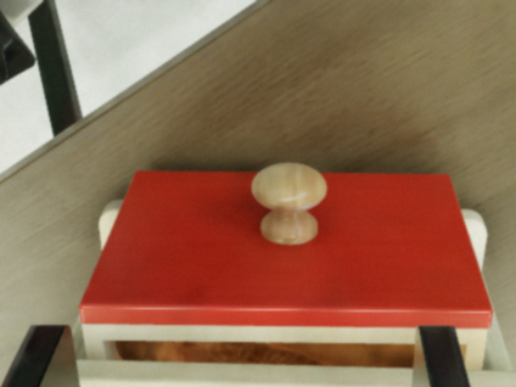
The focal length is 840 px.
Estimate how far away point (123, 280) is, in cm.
24.2
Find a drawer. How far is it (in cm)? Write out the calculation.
Pixel: (167, 282)
Endpoints: (98, 259), (479, 269)
Size in pixels = sqrt((479 - 98)^2 + (269 - 259)^2) = 381 px
Real size: about 11.3 cm
Depth = focal length * real size / size in pixels = 840 * 11.3 / 381 = 24.9 cm
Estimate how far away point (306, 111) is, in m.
0.30
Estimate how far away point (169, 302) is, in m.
0.23
